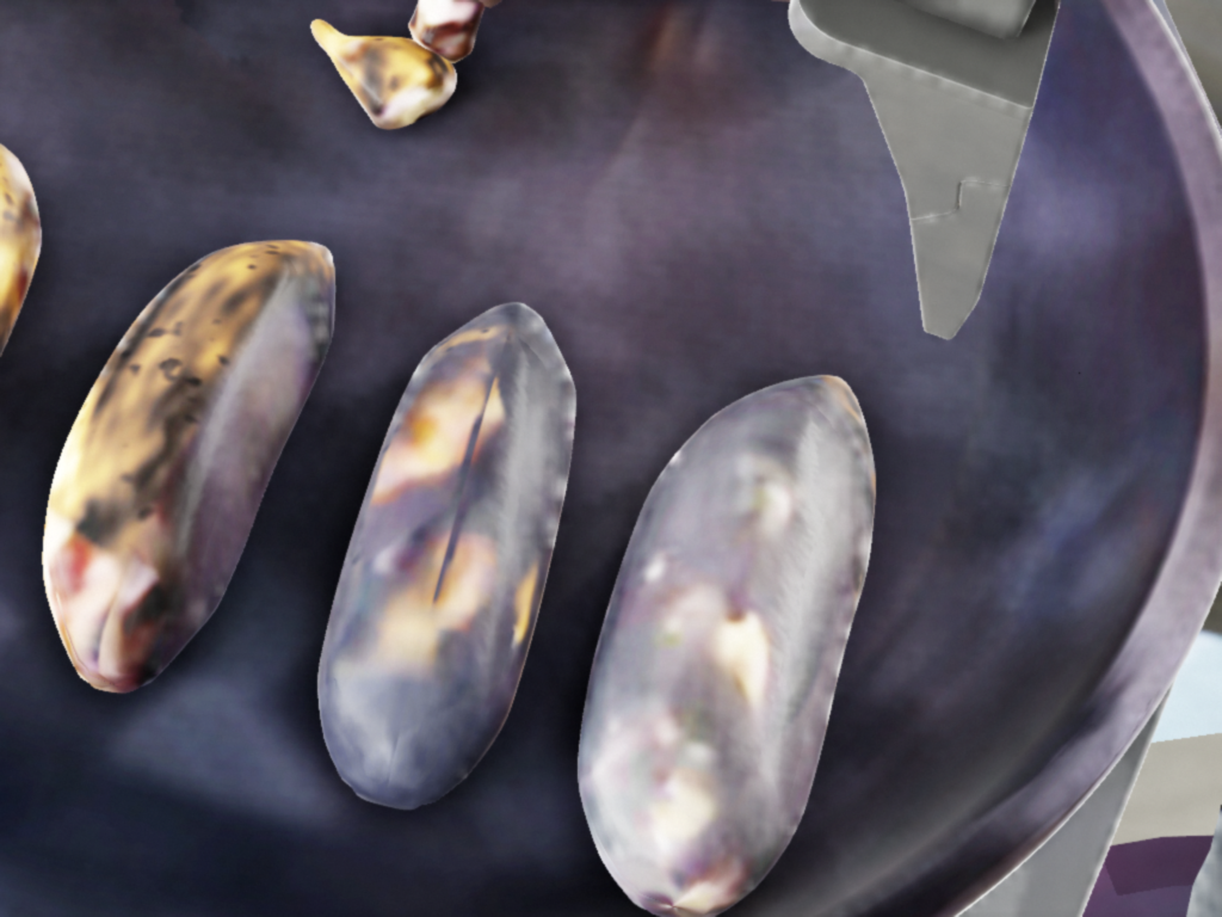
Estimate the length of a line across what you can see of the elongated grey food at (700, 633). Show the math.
Physical span ~ 3.3 cm
Edges: (606, 610), (839, 669)
Span in the image = sqrt((839 - 606)**2 + (669 - 610)**2) = 240 px
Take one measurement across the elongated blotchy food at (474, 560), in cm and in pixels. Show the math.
Physical span ~ 2.7 cm
Edges: (354, 528), (546, 579)
Span in the image = sqrt((546 - 354)**2 + (579 - 528)**2) = 199 px
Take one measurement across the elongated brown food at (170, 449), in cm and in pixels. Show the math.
Physical span ~ 2.8 cm
Edges: (80, 411), (264, 490)
Span in the image = sqrt((264 - 80)**2 + (490 - 411)**2) = 200 px
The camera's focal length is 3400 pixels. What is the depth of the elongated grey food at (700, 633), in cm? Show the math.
Distance = focal length * physical span / span in the image = 3400 * 3.3 / 240 = 46.8 cm
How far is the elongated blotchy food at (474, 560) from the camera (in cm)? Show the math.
Distance = focal length * physical span / span in the image = 3400 * 2.7 / 199 = 46.1 cm
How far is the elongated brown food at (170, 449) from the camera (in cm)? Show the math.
Distance = focal length * physical span / span in the image = 3400 * 2.8 / 200 = 47.6 cm
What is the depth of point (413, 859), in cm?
46.2
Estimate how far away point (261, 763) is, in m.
0.47
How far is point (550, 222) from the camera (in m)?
0.53
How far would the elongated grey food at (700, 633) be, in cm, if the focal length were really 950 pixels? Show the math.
Distance = focal length * physical span / span in the image = 950 * 3.3 / 240 = 13.1 cm
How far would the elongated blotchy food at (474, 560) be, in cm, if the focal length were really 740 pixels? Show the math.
Distance = focal length * physical span / span in the image = 740 * 2.7 / 199 = 10.0 cm
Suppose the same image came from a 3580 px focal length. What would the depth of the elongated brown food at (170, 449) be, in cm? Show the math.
Distance = focal length * physical span / span in the image = 3580 * 2.8 / 200 = 50.1 cm
